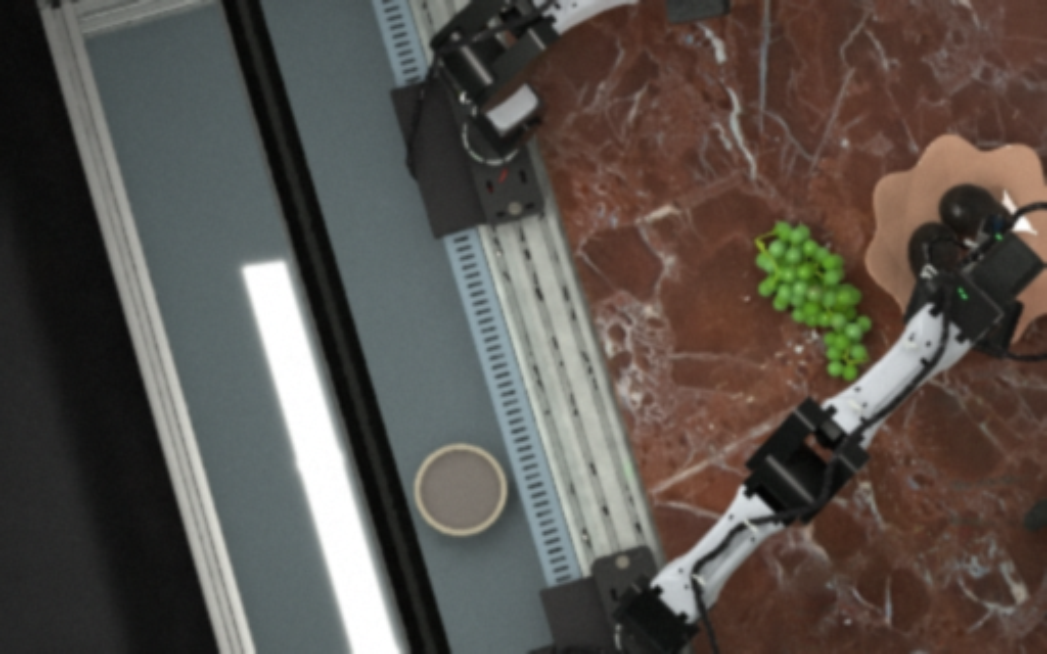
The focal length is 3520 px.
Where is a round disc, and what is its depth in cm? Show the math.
Location: (452, 501)
Edge pixels: (415, 489), (506, 489)
Span in the image = 506 - 415 = 91 px
Real span ≈ 10.3 cm
Depth = focal length * real span / span in the image = 3520 * 10.3 / 91 = 398.4 cm
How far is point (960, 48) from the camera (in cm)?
411.0
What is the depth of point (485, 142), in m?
3.98
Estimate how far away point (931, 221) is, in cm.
400.8
